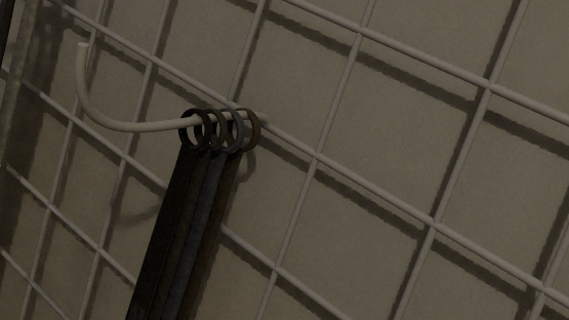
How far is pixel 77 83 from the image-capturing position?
0.275 metres

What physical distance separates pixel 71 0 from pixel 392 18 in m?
0.222

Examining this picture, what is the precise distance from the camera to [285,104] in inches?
15.09

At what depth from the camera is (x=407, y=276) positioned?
1.143ft

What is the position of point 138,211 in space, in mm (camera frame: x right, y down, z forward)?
(-81, 29, 450)

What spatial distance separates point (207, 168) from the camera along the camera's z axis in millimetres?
353

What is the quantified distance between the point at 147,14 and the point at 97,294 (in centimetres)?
16.6

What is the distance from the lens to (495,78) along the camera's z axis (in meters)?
0.301

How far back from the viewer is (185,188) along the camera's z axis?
33.9 centimetres

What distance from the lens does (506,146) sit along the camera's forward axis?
32.0 centimetres

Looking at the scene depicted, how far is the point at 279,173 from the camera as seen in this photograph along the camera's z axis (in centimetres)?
38.7

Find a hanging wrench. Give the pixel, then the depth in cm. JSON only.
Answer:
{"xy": [177, 182], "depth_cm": 33.7}

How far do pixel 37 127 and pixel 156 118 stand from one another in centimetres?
11.2

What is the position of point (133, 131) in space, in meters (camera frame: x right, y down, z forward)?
(-0.057, -0.011, 0.305)

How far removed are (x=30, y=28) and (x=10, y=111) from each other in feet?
0.156
